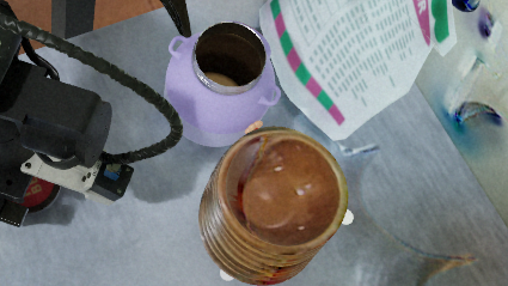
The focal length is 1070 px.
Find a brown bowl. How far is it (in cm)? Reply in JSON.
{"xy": [297, 215], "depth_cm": 94.6}
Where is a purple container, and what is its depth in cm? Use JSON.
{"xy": [213, 102], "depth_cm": 100.1}
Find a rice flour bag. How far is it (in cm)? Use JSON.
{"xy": [379, 17], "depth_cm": 100.3}
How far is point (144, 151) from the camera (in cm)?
90.6
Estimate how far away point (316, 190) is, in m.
0.953
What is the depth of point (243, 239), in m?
0.918
